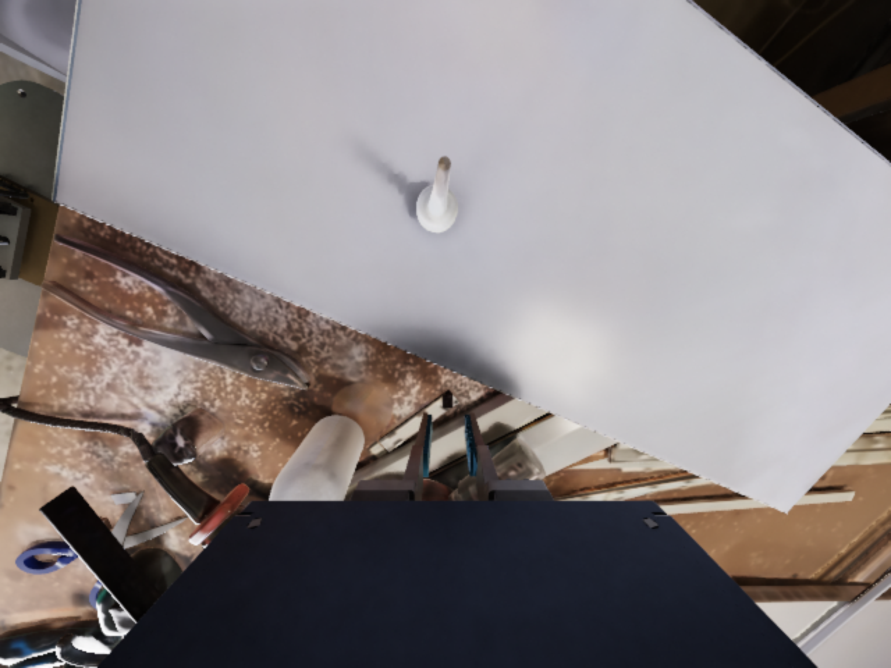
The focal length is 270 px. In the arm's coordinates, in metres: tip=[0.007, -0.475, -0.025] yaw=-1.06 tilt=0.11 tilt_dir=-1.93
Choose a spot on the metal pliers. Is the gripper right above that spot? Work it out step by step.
Metal pliers: pixel (216, 351)
Spot straight below the gripper: (445, 397)
Gap right in the image ~ -0.186 m
Gap up in the image ~ 0.049 m
Image right, in the arm's axes = (cos(yaw), sin(yaw)) = (cos(-1.06), sin(-1.06)) = (0.489, -0.872)
Image up, in the arm's axes = (-sin(yaw), cos(yaw)) = (0.872, 0.489)
Move = gap right * image right + gap up * image up = -0.186 * (0.489, -0.872) + 0.049 * (0.872, 0.489) = (-0.048, 0.186) m
New position = tip + move = (0.007, -0.475) + (-0.048, 0.186) = (-0.041, -0.289) m
Distance to move = sqrt((-0.048)**2 + 0.186**2) = 0.192 m
Lined up (within 0.02 m)? 0.192 >= 0.02, so no
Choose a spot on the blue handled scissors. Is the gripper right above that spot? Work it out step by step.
Blue handled scissors: pixel (32, 565)
Spot straight below the gripper: (445, 397)
Gap right in the image ~ -0.404 m
Gap up in the image ~ -0.166 m
Image right, in the arm's axes = (cos(yaw), sin(yaw)) = (cos(-1.06), sin(-1.06)) = (0.489, -0.872)
Image up, in the arm's axes = (-sin(yaw), cos(yaw)) = (0.872, 0.489)
Move = gap right * image right + gap up * image up = -0.404 * (0.489, -0.872) + (-0.166) * (0.872, 0.489) = (-0.342, 0.271) m
New position = tip + move = (0.007, -0.475) + (-0.342, 0.271) = (-0.335, -0.204) m
Distance to move = sqrt((-0.342)**2 + 0.271**2) = 0.436 m
Lined up (within 0.02 m)? 0.436 >= 0.02, so no
